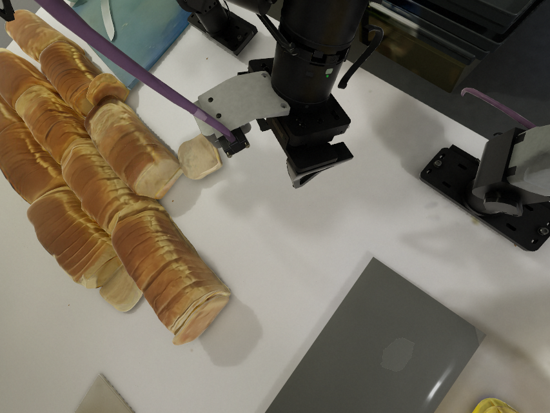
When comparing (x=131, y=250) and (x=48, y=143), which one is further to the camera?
(x=48, y=143)

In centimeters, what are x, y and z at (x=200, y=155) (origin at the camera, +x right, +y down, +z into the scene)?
(-16.6, -11.6, 57.9)

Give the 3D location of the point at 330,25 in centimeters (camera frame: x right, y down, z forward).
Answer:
(3.7, -11.9, 16.0)

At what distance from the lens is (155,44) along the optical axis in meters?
0.722

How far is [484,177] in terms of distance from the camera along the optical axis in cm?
27.9

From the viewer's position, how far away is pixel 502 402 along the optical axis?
1.093 feet

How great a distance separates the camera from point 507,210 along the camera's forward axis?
28.3cm

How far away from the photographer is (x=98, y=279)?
57.8cm

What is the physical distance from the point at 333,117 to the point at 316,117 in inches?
0.69

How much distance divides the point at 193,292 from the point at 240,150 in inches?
13.29

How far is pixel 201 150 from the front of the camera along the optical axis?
58.1 cm

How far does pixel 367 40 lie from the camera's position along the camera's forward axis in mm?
1346

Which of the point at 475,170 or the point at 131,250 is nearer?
the point at 475,170

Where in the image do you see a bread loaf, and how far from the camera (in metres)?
(39, 30), 0.776 metres

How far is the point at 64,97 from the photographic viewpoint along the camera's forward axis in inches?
26.90

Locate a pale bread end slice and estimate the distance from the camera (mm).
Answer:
(207,160), 570 mm

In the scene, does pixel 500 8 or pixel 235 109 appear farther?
pixel 500 8

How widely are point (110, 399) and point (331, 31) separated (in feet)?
2.500

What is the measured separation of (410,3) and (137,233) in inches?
53.19
